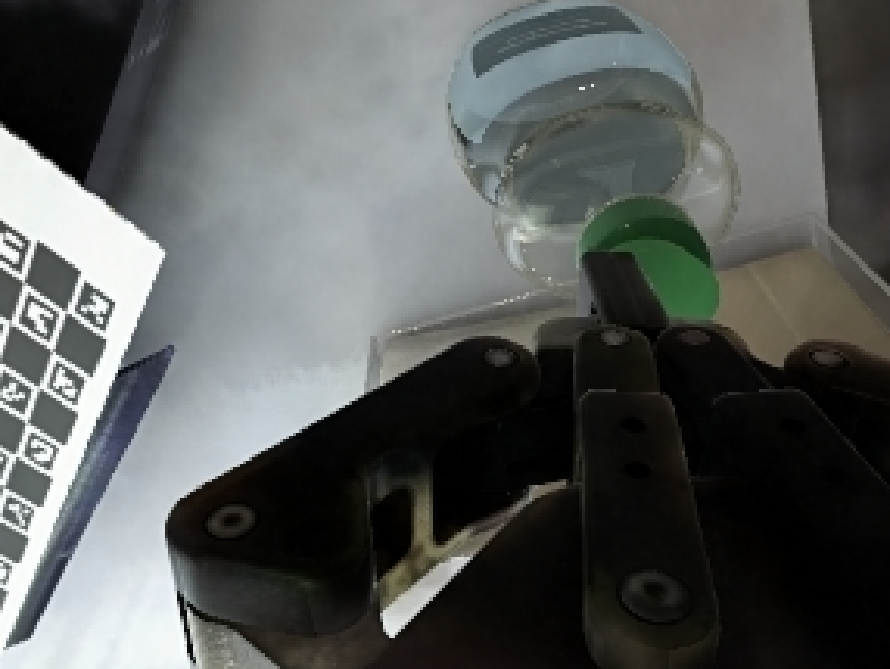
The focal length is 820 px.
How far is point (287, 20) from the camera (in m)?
0.36
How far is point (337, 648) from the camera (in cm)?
8.3
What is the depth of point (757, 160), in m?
0.41
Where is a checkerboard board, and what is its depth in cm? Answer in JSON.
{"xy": [1, 427], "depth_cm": 37.1}
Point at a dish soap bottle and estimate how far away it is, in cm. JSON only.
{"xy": [552, 160], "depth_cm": 20.8}
